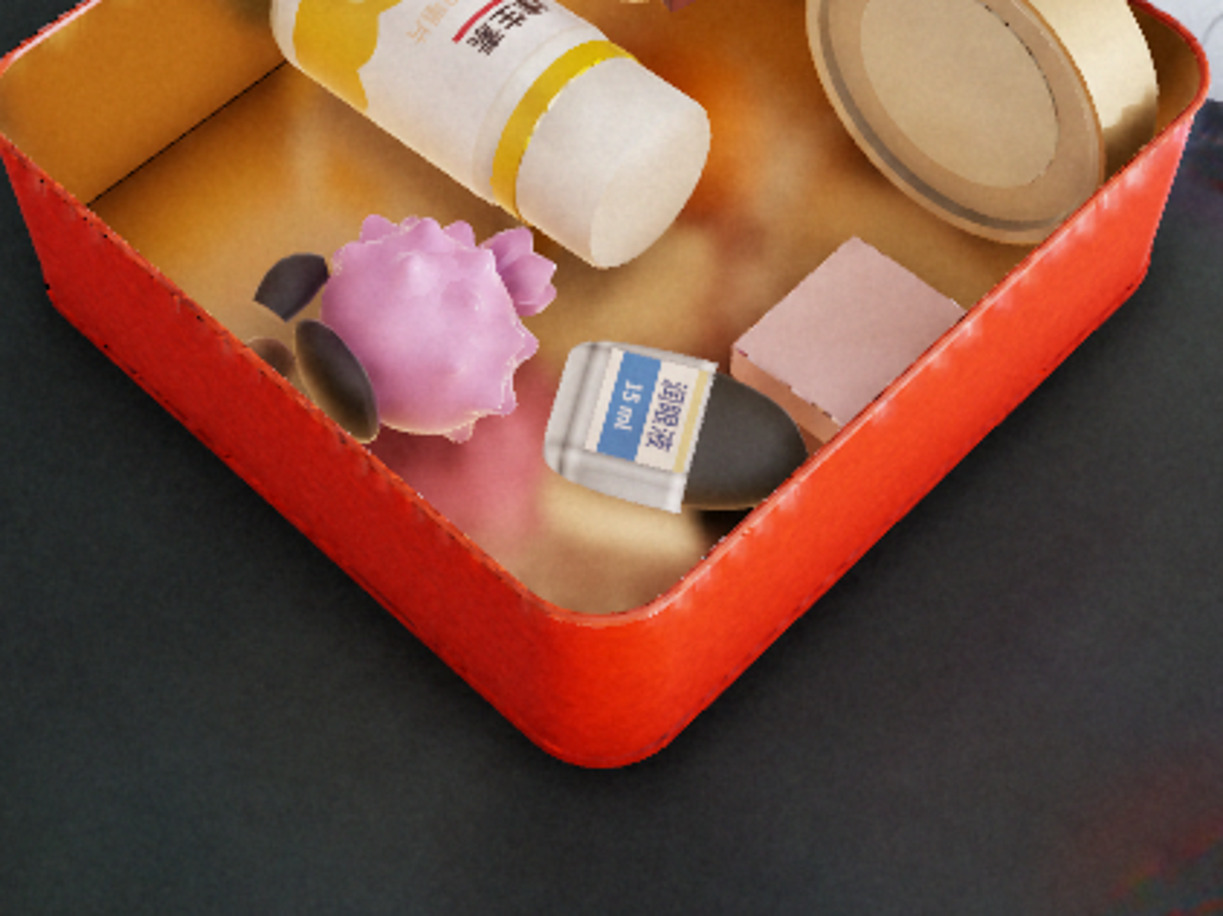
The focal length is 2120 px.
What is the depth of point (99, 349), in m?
0.44
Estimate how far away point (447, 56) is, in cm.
42.7
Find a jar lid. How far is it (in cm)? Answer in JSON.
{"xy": [957, 108], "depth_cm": 42.1}
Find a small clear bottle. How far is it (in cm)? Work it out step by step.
Position in the image: (598, 404)
Edge pixels: (607, 495), (644, 348)
Span in pixels = √((644 - 607)² + (495 - 348)²) = 152 px
Real span ≈ 3.0 cm
Depth = focal length · real span / span in pixels = 2120 · 3.0 / 152 = 41.8 cm
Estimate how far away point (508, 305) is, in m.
0.40
